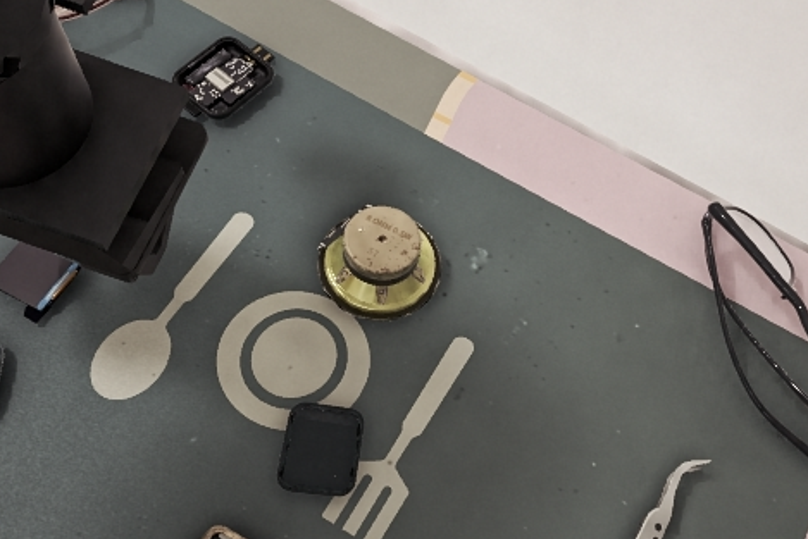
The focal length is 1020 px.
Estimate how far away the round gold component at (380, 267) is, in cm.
48.5
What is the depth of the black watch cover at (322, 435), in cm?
45.3
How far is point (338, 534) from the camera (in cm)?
43.9
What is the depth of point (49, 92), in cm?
31.4
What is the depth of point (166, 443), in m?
0.445
